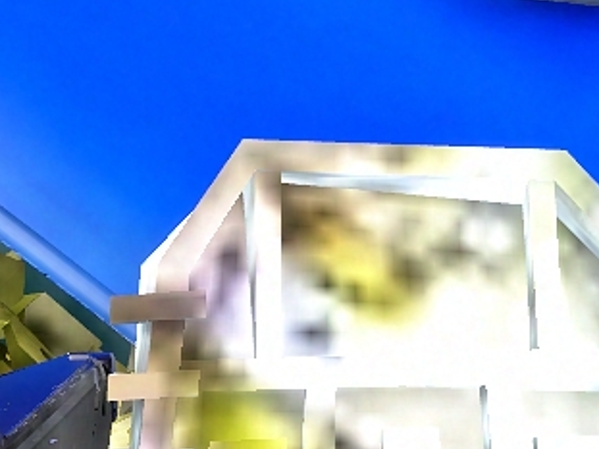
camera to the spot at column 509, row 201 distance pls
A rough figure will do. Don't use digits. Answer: ten centimetres
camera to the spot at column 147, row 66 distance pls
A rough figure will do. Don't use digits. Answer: fifteen centimetres
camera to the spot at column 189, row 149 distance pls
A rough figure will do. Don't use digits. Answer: fourteen centimetres
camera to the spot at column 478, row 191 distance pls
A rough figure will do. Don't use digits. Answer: ten centimetres
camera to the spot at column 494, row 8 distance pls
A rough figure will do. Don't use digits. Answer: fourteen centimetres
